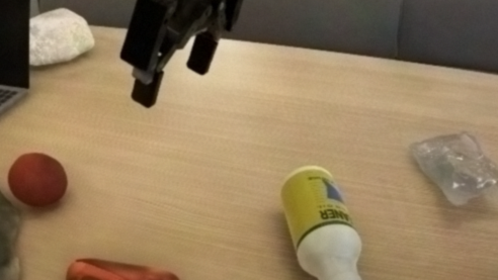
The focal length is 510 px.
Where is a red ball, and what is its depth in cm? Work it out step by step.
Location: (38, 176)
Opposite edges: (37, 152), (37, 207)
Size in pixels = 207 - 152 = 55 px
Physical size ≈ 7.0 cm
Distance = focal length × physical size / size in pixels = 510 × 7.0 / 55 = 64.9 cm
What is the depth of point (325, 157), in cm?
73.4
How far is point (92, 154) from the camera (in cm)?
75.4
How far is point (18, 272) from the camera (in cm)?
52.2
